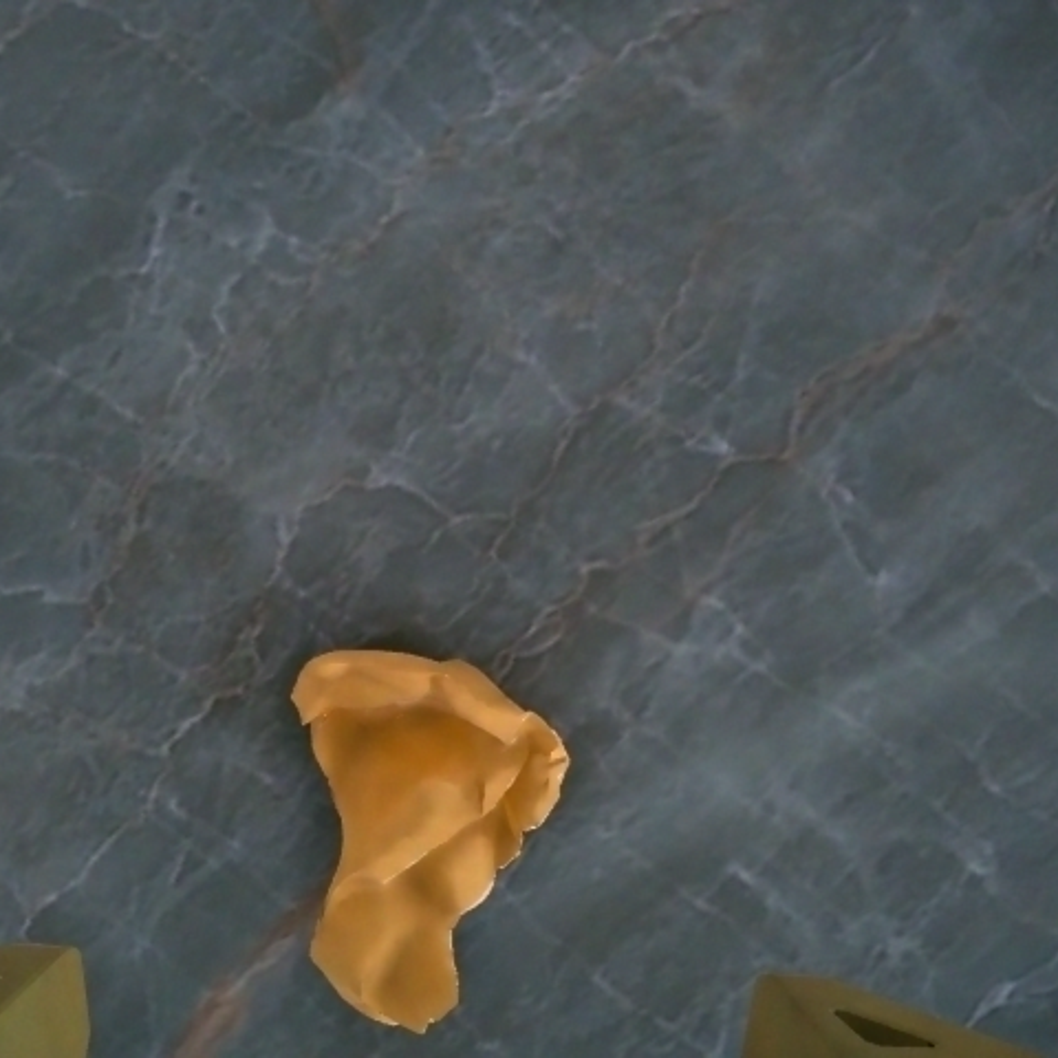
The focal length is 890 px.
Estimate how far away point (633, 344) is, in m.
0.13
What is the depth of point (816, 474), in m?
0.13
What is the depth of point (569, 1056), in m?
0.14
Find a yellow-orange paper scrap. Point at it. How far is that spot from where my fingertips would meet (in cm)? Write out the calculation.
Where the fingertips would meet: pixel (426, 979), depth ≈ 9.1 cm
Yellow-orange paper scrap: pixel (419, 827), depth ≈ 11.3 cm
Forward = object depth - fingertip depth = 11.3 - 9.1 = 2.2 cm
Right of the fingertips ≈ -0.1 cm
Down from the fingertips ≈ -0.8 cm
Total distance = sqrt(forward^2 + right^2 + down^2) = sqrt(2.2^2 + (-0.1)^2 + (-0.8)^2) = 2.3 cm
